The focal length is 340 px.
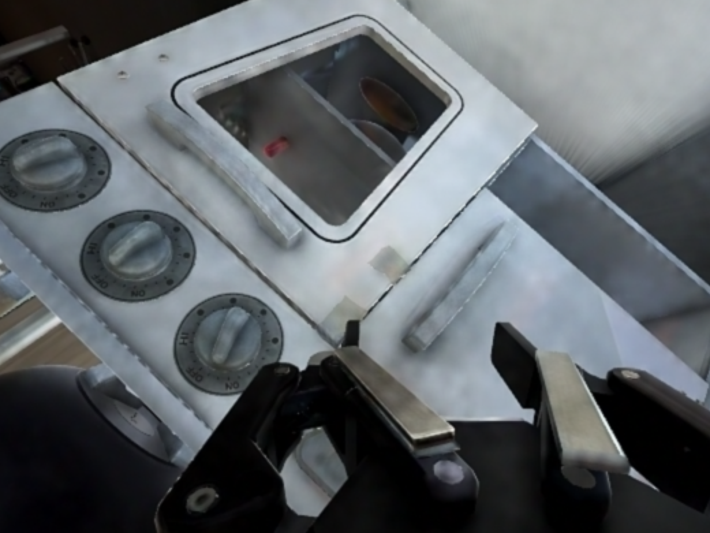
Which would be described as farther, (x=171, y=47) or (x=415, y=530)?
(x=171, y=47)

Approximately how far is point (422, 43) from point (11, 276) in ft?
1.276

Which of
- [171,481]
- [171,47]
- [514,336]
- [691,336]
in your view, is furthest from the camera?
[691,336]

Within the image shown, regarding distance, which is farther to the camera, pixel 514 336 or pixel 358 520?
pixel 514 336

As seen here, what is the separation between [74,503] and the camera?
160 mm

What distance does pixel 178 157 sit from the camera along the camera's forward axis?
0.229 m

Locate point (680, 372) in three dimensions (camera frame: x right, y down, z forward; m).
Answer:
(0.258, 0.085, 0.253)

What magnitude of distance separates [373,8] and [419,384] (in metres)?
0.347

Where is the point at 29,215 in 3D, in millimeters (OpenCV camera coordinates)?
(-182, -27, 196)

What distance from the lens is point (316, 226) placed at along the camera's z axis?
23.3cm

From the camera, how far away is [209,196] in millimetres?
224

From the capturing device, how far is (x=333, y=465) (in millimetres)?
177

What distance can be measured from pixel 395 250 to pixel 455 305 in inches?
2.36

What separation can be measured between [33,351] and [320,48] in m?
1.549

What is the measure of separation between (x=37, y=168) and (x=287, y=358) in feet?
0.581

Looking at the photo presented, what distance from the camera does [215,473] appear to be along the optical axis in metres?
0.070

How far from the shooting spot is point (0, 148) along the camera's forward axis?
0.680ft

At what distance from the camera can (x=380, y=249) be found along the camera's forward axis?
23.7cm

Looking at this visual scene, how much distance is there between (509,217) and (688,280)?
205 mm

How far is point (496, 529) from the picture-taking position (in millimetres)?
59

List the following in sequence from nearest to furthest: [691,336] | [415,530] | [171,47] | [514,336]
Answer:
[415,530], [514,336], [171,47], [691,336]

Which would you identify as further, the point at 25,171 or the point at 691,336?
the point at 691,336

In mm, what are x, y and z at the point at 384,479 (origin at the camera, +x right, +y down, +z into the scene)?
(7, 47, 71)
